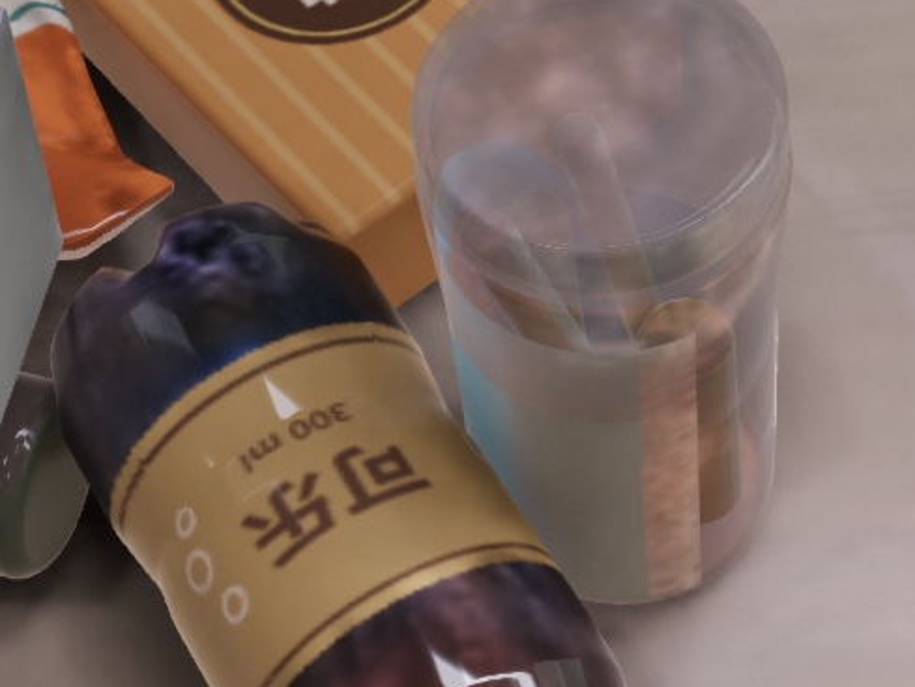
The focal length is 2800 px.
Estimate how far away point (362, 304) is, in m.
0.46
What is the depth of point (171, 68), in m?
0.52
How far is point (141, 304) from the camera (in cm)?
45.8
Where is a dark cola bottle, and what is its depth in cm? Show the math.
Position in the image: (320, 493)
Edge pixels: (183, 641), (488, 461)
Size in the image = sqrt((488 - 183)**2 + (641 - 461)**2) = 354 px
Actual size ~ 5.7 cm
Distance from the camera = focal length * actual size / size in the image = 2800 * 5.7 / 354 = 45.1 cm
